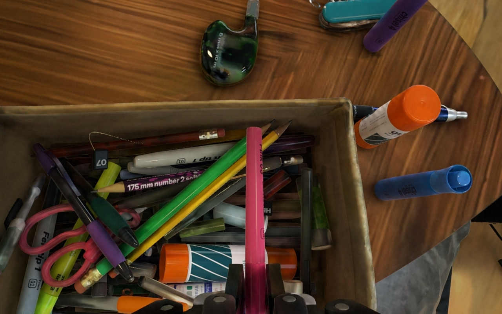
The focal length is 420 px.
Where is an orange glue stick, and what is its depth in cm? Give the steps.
Pixel: (368, 128)
Endpoints: (369, 113), (385, 142)
Size in pixels = √((385 − 369)² + (142 − 113)²) = 33 px
True size ≈ 2.6 cm
Distance from the camera = focal length × true size / size in pixels = 420 × 2.6 / 33 = 33.1 cm
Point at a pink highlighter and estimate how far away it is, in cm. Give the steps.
Pixel: (255, 210)
Endpoints: (255, 126), (255, 263)
Size in pixels = 263 − 126 = 137 px
True size ≈ 6.7 cm
Distance from the camera = focal length × true size / size in pixels = 420 × 6.7 / 137 = 20.5 cm
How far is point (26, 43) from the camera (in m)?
0.366
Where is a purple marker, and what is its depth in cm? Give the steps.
Pixel: (399, 13)
Endpoints: (385, 13), (401, 28)
Size in pixels = √((401 − 385)² + (28 − 13)²) = 22 px
True size ≈ 1.8 cm
Distance from the camera = focal length × true size / size in pixels = 420 × 1.8 / 22 = 34.4 cm
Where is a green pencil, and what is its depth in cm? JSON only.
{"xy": [162, 218], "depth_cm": 29.2}
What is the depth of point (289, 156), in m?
0.341
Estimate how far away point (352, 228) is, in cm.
28.3
